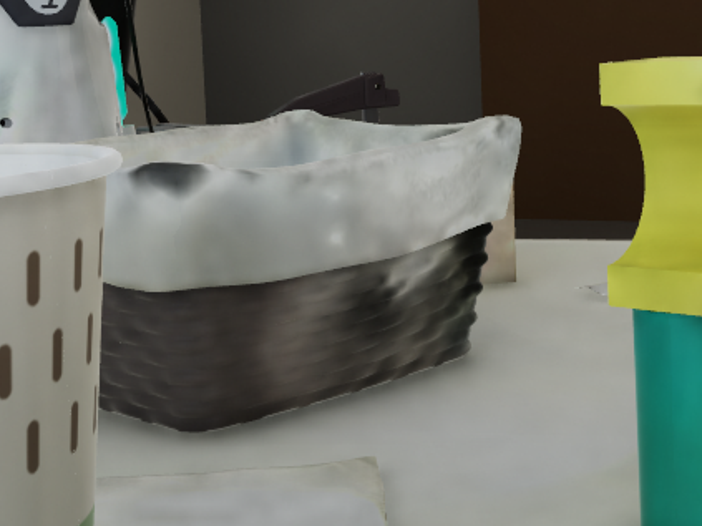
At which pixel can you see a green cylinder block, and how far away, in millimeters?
(679,513), 343 millimeters

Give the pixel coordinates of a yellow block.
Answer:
(689, 191)

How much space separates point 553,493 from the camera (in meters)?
0.397

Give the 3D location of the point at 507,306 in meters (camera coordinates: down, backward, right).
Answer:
(0.020, -0.655, 0.073)

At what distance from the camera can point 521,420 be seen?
469mm

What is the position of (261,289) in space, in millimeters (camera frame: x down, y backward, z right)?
(9, -470, -30)

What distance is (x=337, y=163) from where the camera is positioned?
478 mm

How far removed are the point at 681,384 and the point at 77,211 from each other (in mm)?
176

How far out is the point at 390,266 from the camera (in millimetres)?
507

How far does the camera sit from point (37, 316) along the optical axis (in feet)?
0.687

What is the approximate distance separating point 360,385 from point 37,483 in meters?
0.304

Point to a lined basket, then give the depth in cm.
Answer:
(354, 241), 48.8 cm

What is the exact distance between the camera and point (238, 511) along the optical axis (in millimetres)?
390

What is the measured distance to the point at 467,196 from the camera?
0.530 meters

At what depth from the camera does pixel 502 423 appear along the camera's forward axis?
0.466 meters

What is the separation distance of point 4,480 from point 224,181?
9.60 inches
